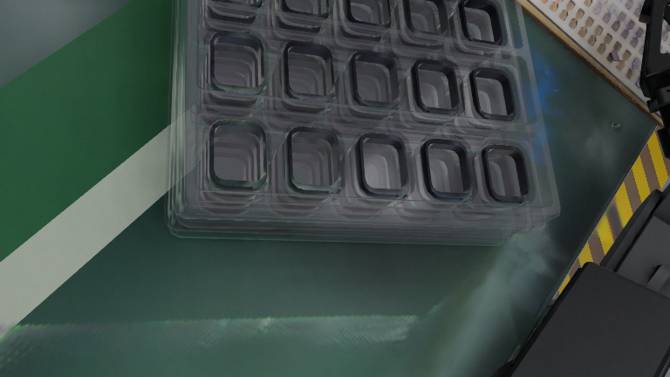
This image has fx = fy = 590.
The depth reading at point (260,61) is 17.2 in.
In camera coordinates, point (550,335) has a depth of 16.7 in.
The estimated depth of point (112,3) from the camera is 19.5 in.
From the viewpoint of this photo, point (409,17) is 19.6 in away.
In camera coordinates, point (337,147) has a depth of 17.1 in.
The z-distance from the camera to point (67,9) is 18.9 in.
